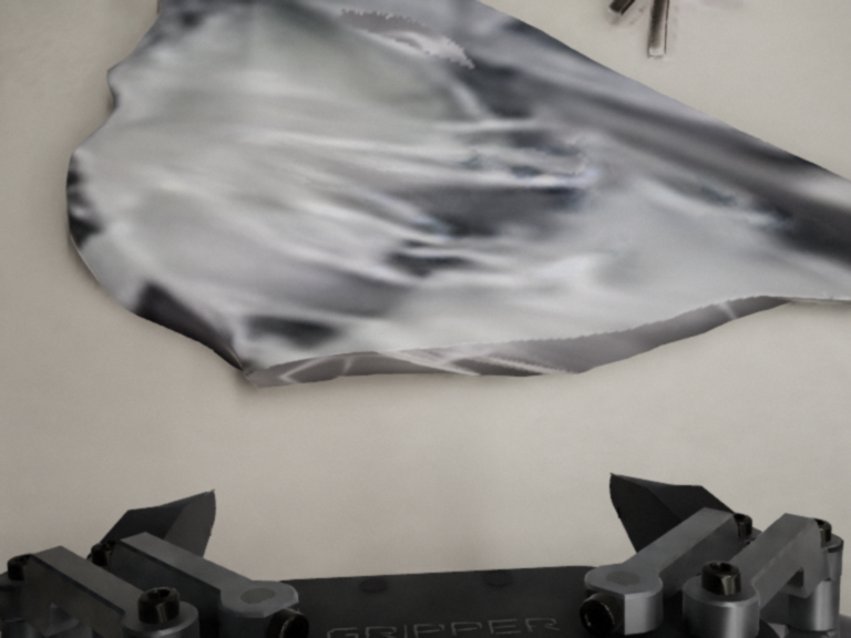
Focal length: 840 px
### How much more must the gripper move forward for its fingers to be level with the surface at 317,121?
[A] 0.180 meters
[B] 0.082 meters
A

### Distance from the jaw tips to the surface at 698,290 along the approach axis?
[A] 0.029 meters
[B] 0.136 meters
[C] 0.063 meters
B

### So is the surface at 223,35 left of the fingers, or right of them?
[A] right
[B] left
B

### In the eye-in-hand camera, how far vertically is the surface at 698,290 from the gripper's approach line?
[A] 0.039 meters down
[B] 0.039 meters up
B

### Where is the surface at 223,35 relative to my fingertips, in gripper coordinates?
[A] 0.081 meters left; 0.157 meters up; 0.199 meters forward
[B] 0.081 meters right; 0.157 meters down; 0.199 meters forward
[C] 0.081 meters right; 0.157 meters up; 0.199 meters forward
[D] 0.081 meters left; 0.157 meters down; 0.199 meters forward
A

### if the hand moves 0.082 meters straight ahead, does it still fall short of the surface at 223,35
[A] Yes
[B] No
A

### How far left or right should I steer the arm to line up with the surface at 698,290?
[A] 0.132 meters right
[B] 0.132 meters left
A

